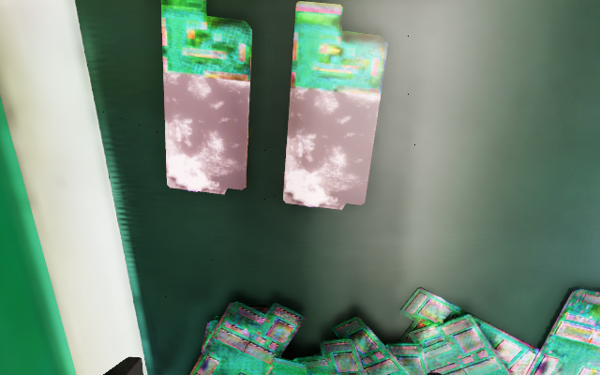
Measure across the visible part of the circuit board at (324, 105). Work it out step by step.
Physical size: about 3.9 cm
Opposite edges: (289, 103), (378, 109)
Size in pixels = sqrt((378 - 289)^2 + (109 - 103)^2) = 89 px
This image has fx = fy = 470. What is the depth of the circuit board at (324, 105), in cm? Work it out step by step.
Distance = focal length * physical size / size in pixels = 470 * 3.9 / 89 = 20.6 cm
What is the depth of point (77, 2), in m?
0.207
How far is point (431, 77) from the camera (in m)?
0.203
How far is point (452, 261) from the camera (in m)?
0.237
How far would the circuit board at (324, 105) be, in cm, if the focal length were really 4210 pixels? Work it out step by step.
Distance = focal length * physical size / size in pixels = 4210 * 3.9 / 89 = 184.5 cm
